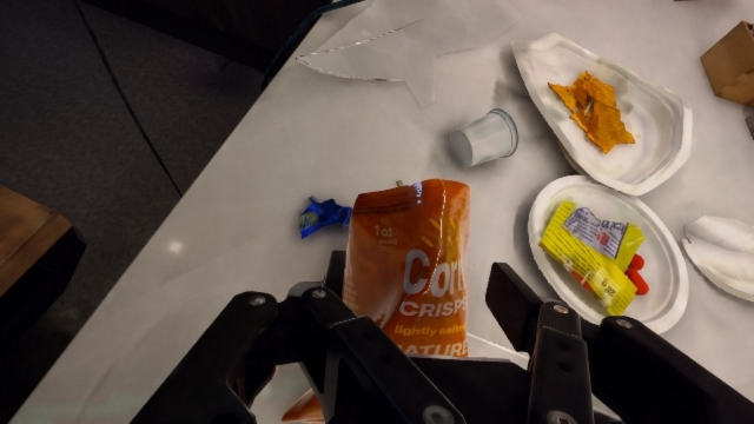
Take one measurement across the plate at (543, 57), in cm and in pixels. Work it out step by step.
Actual span: about 18.6 cm
Edge pixels: (523, 80), (685, 161)
Span in pixels = sqrt((685 - 523)^2 + (161 - 80)^2) = 181 px
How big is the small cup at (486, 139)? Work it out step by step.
Actual span: about 6.2 cm
Edge pixels: (453, 156), (515, 125)
Span in pixels = sqrt((515 - 453)^2 + (156 - 125)^2) = 69 px
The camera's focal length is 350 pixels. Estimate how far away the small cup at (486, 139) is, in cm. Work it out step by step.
Distance from the camera = focal length * actual span / span in pixels = 350 * 6.2 / 69 = 31.4 cm
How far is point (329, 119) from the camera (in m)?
0.34
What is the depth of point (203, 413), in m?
0.07
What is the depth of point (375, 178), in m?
0.32
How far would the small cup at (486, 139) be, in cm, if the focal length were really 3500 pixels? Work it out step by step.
Distance from the camera = focal length * actual span / span in pixels = 3500 * 6.2 / 69 = 314.5 cm
